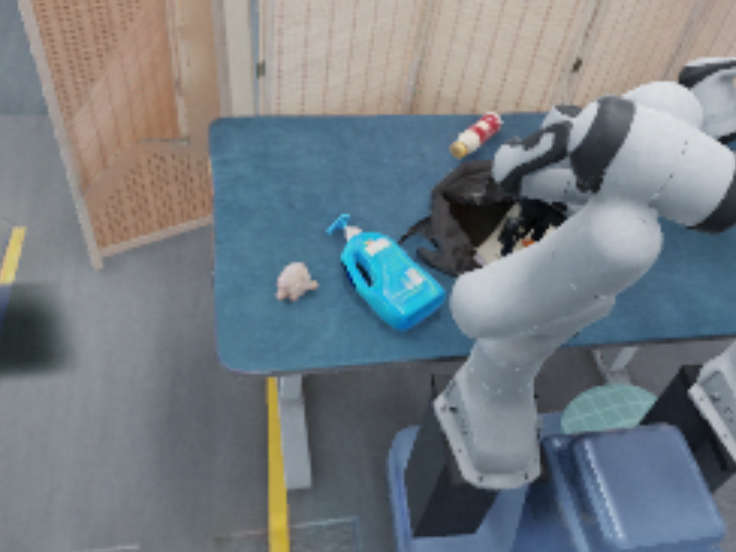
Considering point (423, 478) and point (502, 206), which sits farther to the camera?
point (502, 206)

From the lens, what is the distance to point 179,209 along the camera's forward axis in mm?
2405

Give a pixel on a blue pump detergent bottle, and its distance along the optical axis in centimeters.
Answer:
[417, 291], 149.6 centimeters

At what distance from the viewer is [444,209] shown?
1.67 metres

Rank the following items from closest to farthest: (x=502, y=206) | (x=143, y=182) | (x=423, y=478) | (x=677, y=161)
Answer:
1. (x=677, y=161)
2. (x=423, y=478)
3. (x=502, y=206)
4. (x=143, y=182)

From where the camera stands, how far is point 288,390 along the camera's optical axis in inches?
84.61

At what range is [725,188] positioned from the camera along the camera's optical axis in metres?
0.83

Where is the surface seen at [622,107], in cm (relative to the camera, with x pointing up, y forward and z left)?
(19.2, 83.6, -29.0)

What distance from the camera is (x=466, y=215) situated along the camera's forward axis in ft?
5.61

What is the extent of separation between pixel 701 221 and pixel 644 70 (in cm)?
151.5

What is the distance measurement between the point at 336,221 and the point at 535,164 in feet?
1.88

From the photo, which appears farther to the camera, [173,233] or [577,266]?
[173,233]

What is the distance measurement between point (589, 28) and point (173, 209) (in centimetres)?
137.1

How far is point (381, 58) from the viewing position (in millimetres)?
1939

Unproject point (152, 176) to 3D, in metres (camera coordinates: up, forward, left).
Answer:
(0.302, 2.249, 0.653)

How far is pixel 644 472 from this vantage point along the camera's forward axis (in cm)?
135.6

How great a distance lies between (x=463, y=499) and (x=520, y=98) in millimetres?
1072

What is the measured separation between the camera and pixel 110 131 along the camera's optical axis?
2054mm
